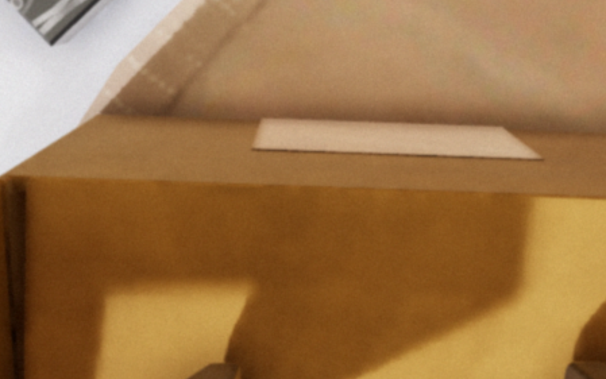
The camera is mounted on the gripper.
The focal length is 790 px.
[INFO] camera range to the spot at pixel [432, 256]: 0.108 m
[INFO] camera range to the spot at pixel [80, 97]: 0.237 m
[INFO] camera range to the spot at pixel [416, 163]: 0.124 m
